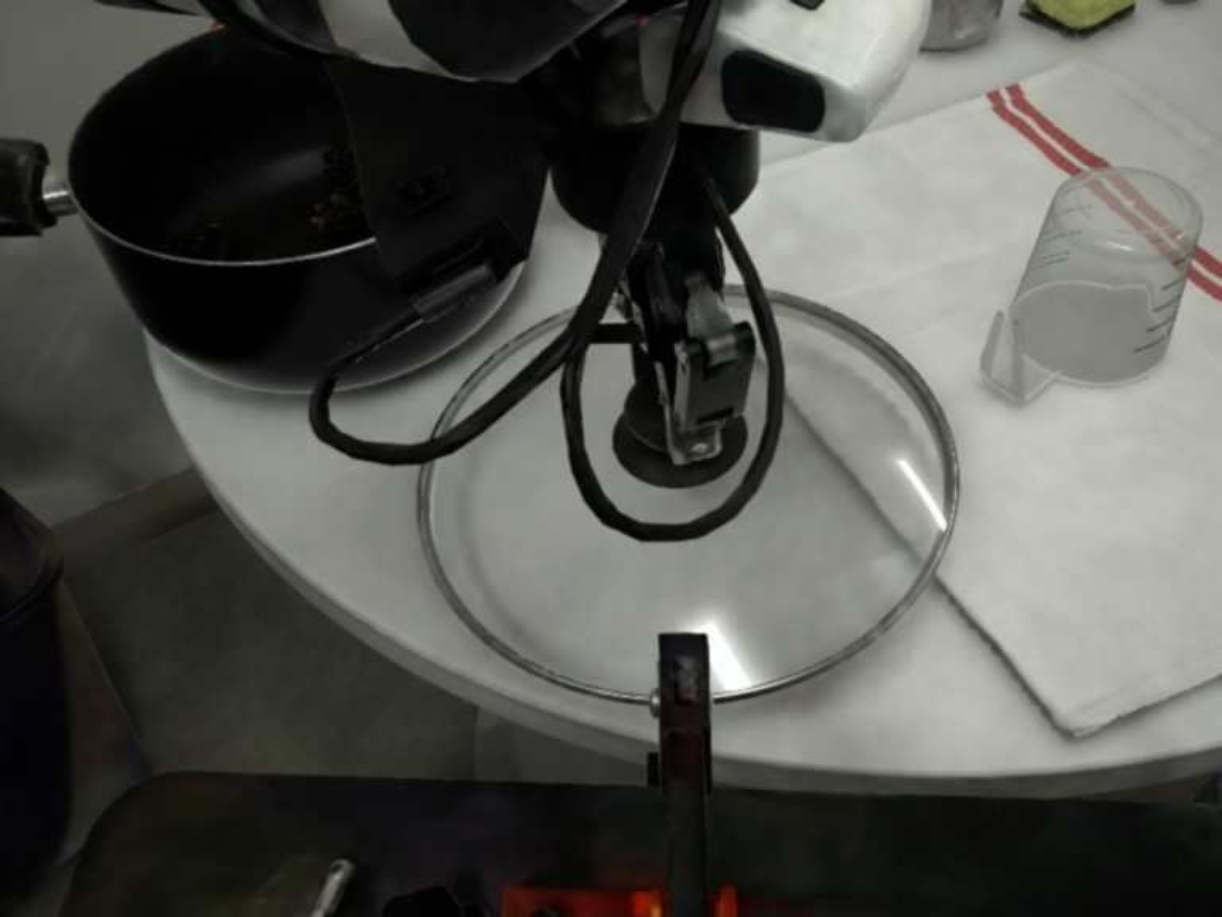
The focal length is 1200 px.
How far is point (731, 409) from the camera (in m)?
0.457
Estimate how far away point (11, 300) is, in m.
1.275
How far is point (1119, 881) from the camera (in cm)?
35.4
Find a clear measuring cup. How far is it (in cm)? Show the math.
Pixel: (1103, 303)
Opposite edges: (1064, 380), (1139, 168)
Size in the image = √((1139 − 1064)² + (380 − 168)²) = 225 px
True size ≈ 10.9 cm
Distance = focal length × true size / size in the image = 1200 × 10.9 / 225 = 58.1 cm
